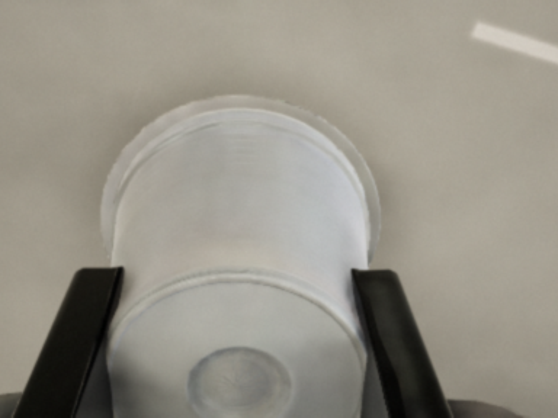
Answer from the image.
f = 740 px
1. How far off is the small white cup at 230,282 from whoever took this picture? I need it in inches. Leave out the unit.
3.6
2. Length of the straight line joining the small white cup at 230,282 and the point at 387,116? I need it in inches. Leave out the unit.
3.1
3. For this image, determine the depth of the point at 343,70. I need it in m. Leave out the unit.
0.152
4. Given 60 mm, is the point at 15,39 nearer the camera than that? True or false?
false
